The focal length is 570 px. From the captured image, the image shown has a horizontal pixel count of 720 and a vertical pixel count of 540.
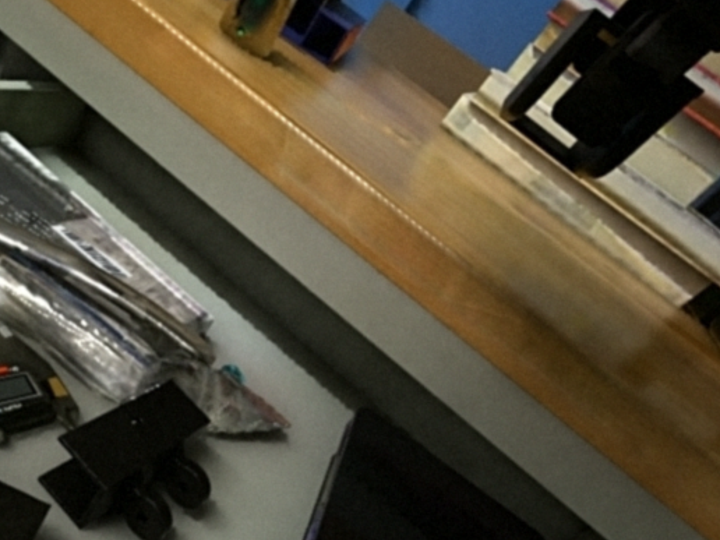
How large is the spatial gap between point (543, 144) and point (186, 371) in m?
0.196

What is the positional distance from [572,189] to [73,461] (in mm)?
515

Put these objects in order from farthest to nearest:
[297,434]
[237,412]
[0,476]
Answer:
[297,434], [237,412], [0,476]

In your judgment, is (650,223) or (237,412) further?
(650,223)

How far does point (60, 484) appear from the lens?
0.221 meters

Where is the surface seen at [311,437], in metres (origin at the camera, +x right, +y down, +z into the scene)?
(-0.033, 0.111, 0.366)

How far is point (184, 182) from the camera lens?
14.11 inches

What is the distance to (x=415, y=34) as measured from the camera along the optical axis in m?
1.053

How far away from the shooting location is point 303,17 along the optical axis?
0.661 metres

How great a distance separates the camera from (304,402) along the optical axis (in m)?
0.391

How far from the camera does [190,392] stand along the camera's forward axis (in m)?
0.290

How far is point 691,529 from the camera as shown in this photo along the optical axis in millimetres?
324

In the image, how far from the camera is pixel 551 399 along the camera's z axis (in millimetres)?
326

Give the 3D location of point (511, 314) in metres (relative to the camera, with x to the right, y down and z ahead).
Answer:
(0.073, 0.027, 0.322)

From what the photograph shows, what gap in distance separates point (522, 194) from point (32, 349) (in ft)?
1.546

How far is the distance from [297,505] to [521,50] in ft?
3.062

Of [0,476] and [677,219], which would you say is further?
[677,219]
